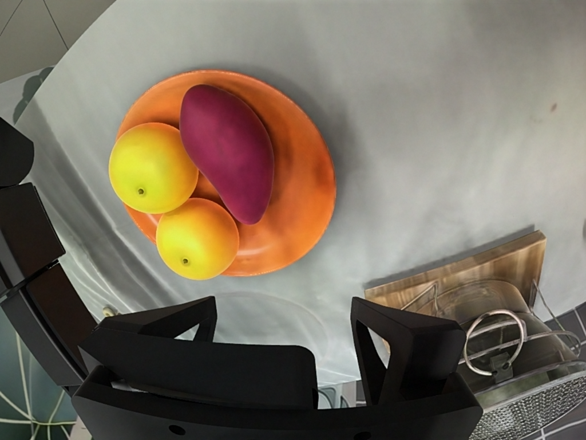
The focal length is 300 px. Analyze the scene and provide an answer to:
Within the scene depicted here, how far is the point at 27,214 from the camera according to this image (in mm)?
185

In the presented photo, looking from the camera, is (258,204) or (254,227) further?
(254,227)

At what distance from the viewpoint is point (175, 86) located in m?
0.20

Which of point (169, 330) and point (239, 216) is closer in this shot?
point (169, 330)

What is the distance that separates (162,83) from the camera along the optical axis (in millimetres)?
191

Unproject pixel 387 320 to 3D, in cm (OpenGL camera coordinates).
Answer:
(3.4, -3.6, -9.9)

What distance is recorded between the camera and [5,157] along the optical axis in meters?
0.17

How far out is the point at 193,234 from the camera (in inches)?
8.76

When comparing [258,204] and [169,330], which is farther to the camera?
[258,204]

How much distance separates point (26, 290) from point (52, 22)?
1.26 m

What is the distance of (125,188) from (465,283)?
32.4cm

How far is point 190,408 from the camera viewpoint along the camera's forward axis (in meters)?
0.05

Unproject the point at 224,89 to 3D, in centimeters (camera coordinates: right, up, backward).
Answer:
(-5.0, 9.6, -20.2)

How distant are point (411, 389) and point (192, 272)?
202 millimetres

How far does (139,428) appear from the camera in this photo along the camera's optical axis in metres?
0.05

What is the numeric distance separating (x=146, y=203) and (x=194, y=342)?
161mm

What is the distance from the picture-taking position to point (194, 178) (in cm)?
21.8
